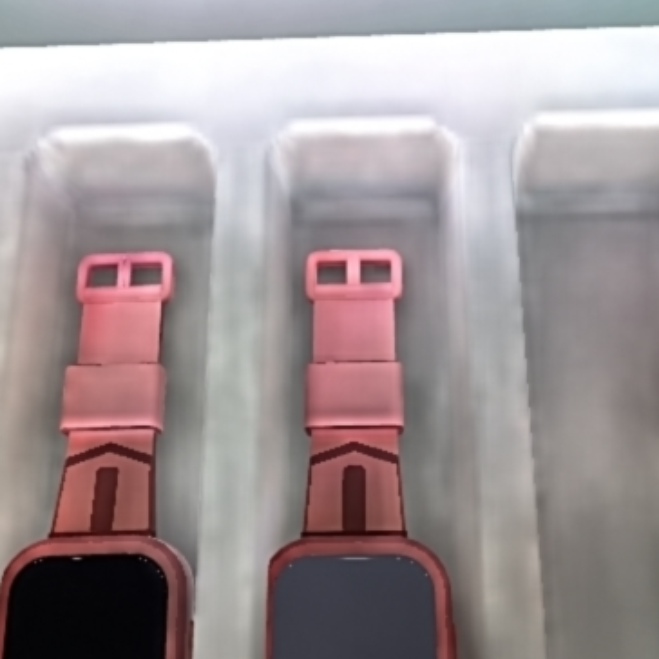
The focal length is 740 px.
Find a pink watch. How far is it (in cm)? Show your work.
Position in the image: (359, 639)
Opposite edges: (267, 580), (448, 580)
Apparent size = 448 - 267 = 181 px
True size ~ 4.1 cm
Distance from the camera = focal length * true size / apparent size = 740 * 4.1 / 181 = 16.8 cm
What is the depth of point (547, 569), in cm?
17.7
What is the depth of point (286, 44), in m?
0.19
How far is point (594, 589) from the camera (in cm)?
17.6
